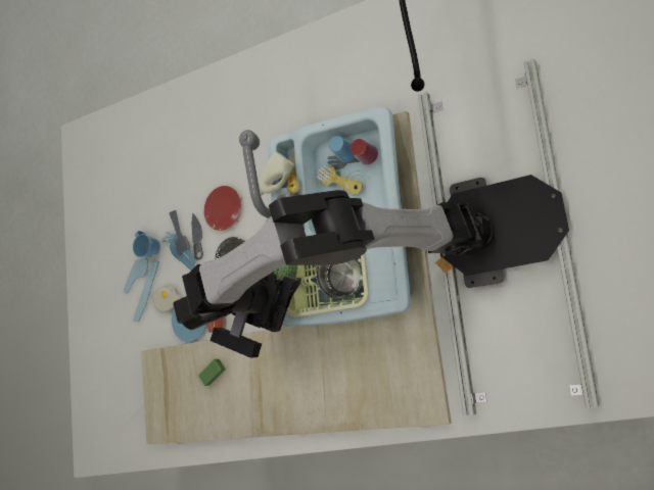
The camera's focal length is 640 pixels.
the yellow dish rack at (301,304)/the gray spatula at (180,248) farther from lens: the gray spatula
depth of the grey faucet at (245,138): 1.11 meters
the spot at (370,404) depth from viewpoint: 1.25 meters
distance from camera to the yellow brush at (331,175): 1.30 meters
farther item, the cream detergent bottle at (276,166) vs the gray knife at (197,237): the gray knife
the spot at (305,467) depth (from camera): 2.13 meters
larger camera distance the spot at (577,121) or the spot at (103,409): the spot at (103,409)
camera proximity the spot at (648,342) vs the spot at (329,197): the spot at (329,197)
